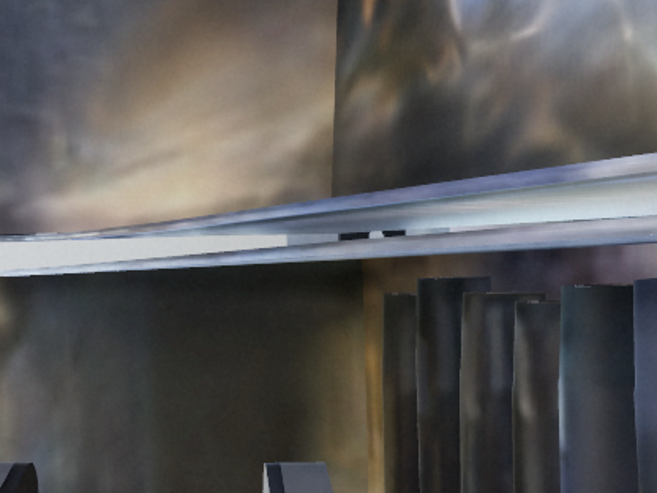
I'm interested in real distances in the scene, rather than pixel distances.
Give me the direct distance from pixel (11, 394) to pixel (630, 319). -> Approximately 18.0 cm.
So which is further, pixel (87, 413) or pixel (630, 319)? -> It's pixel (87, 413).
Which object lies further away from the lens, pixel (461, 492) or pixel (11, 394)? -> Pixel (11, 394) is more distant.
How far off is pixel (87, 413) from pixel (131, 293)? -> It comes to 3.9 cm.
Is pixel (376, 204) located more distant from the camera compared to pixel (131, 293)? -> No
